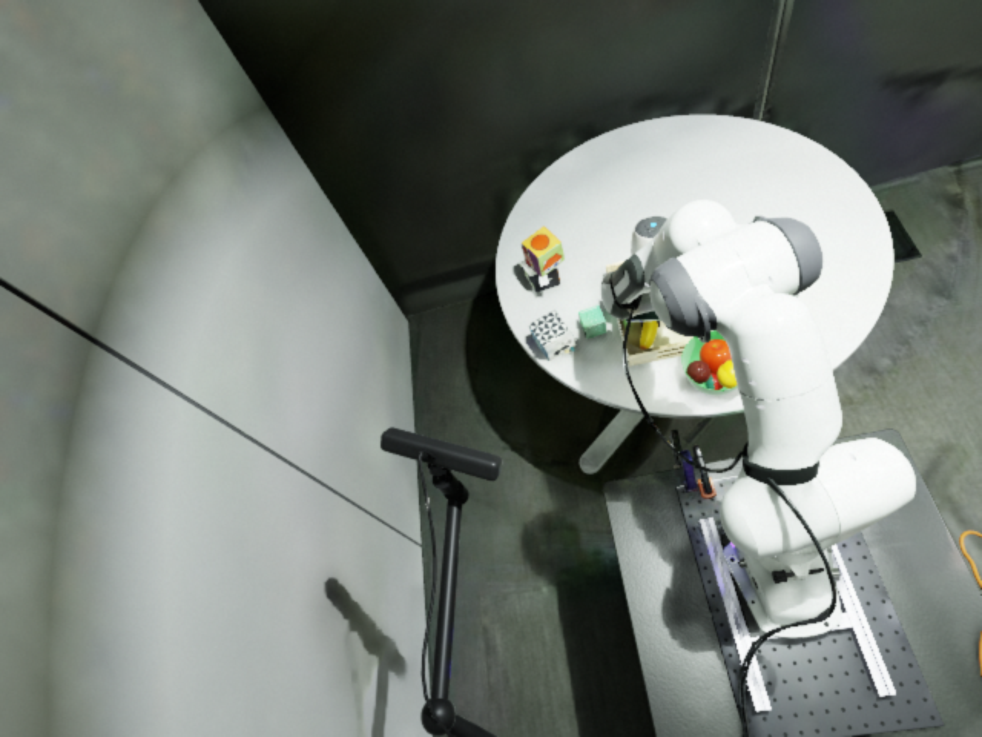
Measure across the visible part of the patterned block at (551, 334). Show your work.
Actual size ≈ 10.4 cm
Edge pixels: (543, 316), (561, 353)
Size in the image = sqrt((561 - 543)^2 + (353 - 316)^2) = 41 px
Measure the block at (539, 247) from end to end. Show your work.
Actual size ≈ 10.4 cm
Edge pixels: (530, 235), (555, 268)
Size in the image = sqrt((555 - 530)^2 + (268 - 235)^2) = 41 px
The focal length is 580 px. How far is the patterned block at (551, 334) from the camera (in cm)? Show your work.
Depth = focal length * actual size / size in the image = 580 * 10.4 / 41 = 147.1 cm
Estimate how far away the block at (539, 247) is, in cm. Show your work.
Depth = focal length * actual size / size in the image = 580 * 10.4 / 41 = 147.1 cm
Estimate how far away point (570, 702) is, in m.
1.769
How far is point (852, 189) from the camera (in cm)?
152.8
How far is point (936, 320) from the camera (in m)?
2.062
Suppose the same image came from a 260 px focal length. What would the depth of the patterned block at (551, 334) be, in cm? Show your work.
Depth = focal length * actual size / size in the image = 260 * 10.4 / 41 = 66.0 cm
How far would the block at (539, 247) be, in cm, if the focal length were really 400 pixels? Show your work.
Depth = focal length * actual size / size in the image = 400 * 10.4 / 41 = 101.5 cm
